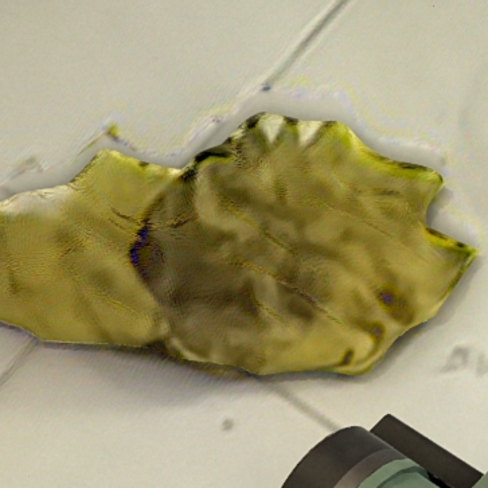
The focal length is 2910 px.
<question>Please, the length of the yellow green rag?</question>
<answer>approx. 0.30 meters</answer>
